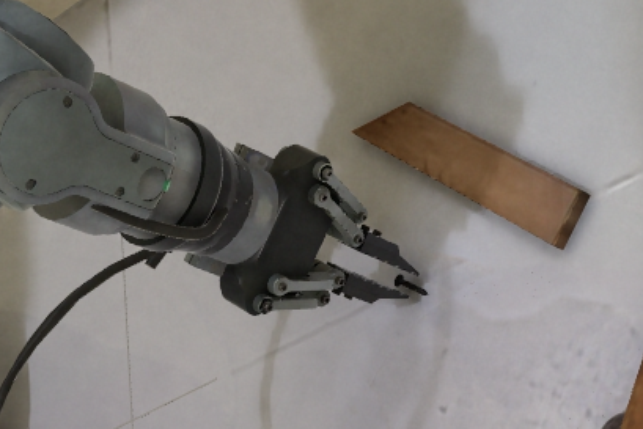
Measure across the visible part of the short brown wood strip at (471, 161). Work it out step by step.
Actual size ≈ 3.3 cm
Opposite edges: (456, 191), (483, 140)
Size in pixels = √((483 - 456)² + (191 - 140)²) = 58 px
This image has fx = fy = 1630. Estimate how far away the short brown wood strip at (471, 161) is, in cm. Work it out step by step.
Depth = focal length · actual size / size in pixels = 1630 · 3.3 / 58 = 92.7 cm
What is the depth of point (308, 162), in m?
0.859
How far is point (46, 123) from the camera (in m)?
0.699
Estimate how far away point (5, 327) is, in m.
1.218
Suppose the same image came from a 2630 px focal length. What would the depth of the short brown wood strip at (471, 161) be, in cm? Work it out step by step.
Depth = focal length · actual size / size in pixels = 2630 · 3.3 / 58 = 149.6 cm
